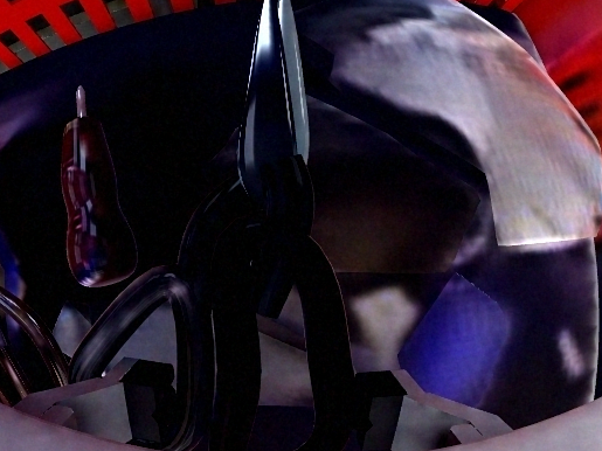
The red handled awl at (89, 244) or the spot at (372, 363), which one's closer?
the red handled awl at (89, 244)
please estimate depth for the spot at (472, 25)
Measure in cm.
about 14.2 centimeters
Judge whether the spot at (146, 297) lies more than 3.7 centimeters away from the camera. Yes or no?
yes
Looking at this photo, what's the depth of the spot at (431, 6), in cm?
about 13.9 centimeters
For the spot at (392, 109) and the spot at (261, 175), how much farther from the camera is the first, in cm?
about 6.3 centimeters
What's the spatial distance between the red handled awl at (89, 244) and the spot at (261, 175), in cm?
about 7.0 centimeters
